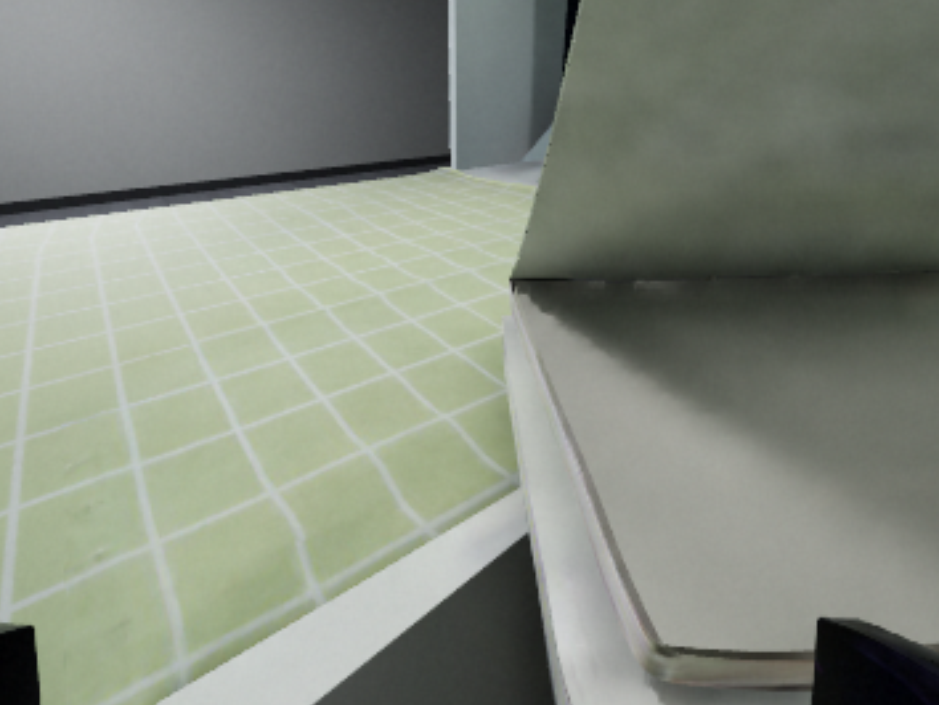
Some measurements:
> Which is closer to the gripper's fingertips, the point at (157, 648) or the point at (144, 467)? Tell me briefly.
It would be the point at (157, 648).
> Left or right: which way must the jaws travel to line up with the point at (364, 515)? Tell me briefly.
Left for the point at (364, 515).
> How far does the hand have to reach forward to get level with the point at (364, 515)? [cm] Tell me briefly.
Close to 11.0 cm.
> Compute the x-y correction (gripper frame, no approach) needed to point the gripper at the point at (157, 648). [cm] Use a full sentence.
It's 7.8 cm left and 4.5 cm down in the gripper's frame.
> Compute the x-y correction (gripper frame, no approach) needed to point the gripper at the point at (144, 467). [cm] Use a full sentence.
It's 12.1 cm left and 1.6 cm down in the gripper's frame.
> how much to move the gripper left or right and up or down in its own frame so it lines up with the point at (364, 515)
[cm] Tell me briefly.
Shift 2.9 cm left and 2.5 cm down.
